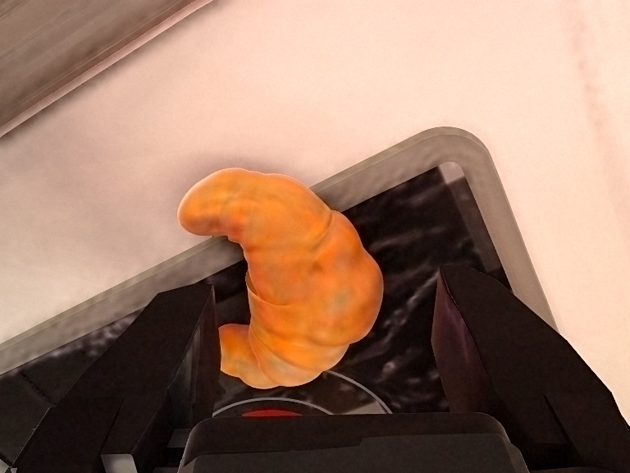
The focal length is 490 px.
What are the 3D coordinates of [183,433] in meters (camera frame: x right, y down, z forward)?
(-0.021, 0.032, 0.079)

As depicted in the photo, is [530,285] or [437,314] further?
[530,285]

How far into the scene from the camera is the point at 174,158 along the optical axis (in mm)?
126

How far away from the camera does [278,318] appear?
115 mm

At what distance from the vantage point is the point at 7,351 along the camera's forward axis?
15.1 centimetres

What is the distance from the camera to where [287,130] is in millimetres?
123

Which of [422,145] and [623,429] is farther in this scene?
[422,145]

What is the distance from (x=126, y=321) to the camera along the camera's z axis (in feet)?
0.476

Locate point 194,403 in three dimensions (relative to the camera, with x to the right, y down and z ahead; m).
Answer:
(-0.022, 0.031, 0.091)

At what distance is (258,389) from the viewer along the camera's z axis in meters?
0.157

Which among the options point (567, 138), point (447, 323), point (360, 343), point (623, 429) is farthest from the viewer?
point (360, 343)

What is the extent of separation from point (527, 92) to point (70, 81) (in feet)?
0.353

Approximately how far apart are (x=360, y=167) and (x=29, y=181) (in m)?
0.087

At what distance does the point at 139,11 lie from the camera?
0.344 feet

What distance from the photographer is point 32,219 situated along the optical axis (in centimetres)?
13.5

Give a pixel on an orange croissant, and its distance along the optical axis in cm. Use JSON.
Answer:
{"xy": [288, 337], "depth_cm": 11.8}
